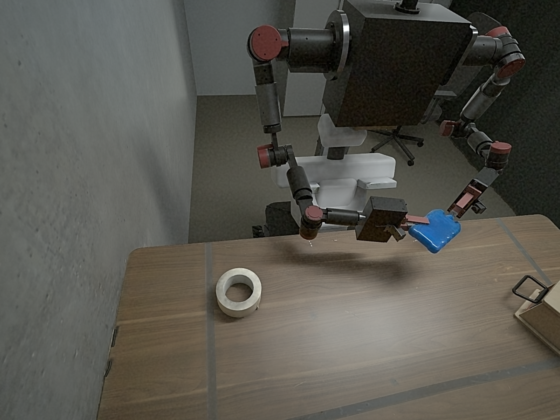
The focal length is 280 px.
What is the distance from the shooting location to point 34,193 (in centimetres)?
44.2

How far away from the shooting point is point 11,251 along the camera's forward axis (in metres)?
0.389

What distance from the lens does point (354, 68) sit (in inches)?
29.64

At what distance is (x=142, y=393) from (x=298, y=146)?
2326mm

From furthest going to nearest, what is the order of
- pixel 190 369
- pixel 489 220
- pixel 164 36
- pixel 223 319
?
pixel 164 36 > pixel 489 220 > pixel 223 319 > pixel 190 369

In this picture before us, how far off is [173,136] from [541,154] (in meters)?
2.596

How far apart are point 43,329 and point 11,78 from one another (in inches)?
14.93

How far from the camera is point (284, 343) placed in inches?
27.58

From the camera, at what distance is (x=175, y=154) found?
64.18 inches

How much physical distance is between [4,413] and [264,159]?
0.753 meters

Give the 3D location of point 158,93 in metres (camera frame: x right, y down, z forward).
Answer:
(-0.559, -0.533, 1.296)

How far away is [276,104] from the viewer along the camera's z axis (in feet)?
2.764

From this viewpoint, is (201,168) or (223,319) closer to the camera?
(223,319)

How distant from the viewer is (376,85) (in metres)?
0.802

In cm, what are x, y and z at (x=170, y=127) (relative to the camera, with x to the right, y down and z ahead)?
(-59.5, -45.2, 154.0)

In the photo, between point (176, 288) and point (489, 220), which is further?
point (489, 220)

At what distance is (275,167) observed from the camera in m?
1.128

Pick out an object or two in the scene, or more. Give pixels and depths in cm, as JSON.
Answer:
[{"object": "blue ice pack", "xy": [442, 230], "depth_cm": 74.2}]
